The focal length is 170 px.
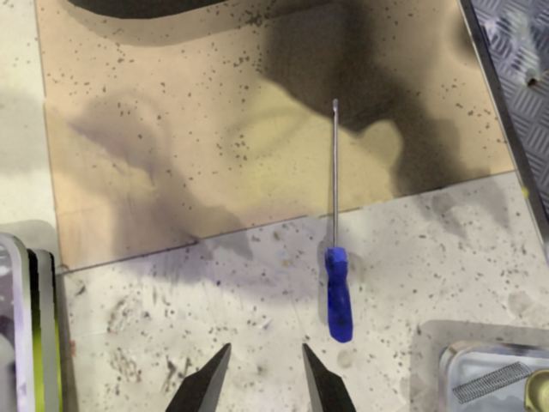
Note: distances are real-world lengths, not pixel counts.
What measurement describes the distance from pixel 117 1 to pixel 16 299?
31.7 cm

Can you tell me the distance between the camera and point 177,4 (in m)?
0.18

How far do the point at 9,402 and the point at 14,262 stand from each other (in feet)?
0.60

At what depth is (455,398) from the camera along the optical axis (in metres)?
0.20

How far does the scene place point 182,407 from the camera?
0.06 metres

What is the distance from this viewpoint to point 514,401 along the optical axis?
0.20 m

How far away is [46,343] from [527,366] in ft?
1.79

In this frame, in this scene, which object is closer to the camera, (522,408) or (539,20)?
(522,408)

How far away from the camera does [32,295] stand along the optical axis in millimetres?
183

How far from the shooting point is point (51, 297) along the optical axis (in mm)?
201

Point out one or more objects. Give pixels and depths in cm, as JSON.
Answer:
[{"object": "blue handled screwdriver", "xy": [341, 293], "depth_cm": 18.4}]

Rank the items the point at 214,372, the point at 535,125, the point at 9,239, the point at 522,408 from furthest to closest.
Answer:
the point at 535,125 → the point at 522,408 → the point at 9,239 → the point at 214,372

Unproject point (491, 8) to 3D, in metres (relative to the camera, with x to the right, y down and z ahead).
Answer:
(0.311, -0.282, 0.240)

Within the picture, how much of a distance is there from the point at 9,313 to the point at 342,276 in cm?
40.5

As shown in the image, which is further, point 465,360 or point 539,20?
point 539,20

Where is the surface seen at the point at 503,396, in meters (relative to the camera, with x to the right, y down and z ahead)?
(0.268, 0.223, 0.197)

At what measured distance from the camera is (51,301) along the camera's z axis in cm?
20.2

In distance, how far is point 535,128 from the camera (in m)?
0.23
